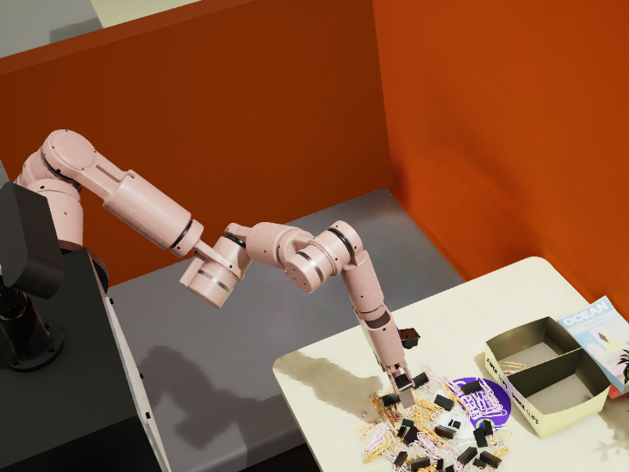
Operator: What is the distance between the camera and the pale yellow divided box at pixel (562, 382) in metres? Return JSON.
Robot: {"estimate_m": 1.41}
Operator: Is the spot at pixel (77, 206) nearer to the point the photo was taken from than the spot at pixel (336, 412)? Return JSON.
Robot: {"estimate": true}
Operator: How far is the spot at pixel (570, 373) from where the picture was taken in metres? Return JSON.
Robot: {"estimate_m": 1.41}
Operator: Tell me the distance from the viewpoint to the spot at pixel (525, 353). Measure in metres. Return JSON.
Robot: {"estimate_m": 1.46}
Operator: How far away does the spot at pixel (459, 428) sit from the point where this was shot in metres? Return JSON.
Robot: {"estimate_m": 1.36}
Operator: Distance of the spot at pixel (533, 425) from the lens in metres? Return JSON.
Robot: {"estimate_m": 1.34}
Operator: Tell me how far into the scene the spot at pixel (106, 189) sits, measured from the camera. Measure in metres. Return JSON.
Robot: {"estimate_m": 1.24}
